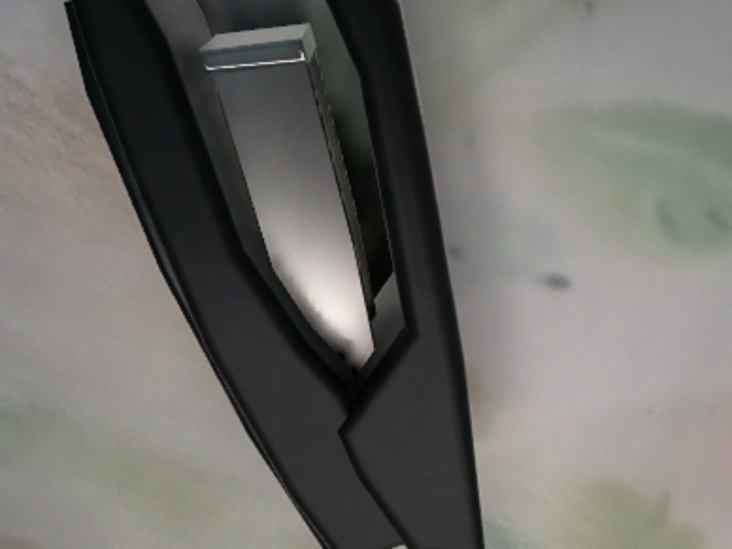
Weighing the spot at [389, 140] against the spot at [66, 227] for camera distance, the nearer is the spot at [389, 140].
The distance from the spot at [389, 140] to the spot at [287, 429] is two inches.
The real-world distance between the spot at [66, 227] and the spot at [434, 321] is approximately three inches.
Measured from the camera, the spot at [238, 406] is six inches away.
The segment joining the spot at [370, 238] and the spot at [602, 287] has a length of two inches.
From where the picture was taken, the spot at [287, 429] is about six inches away.
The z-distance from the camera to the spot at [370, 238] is seven inches.
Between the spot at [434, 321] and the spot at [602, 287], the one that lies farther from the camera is the spot at [602, 287].
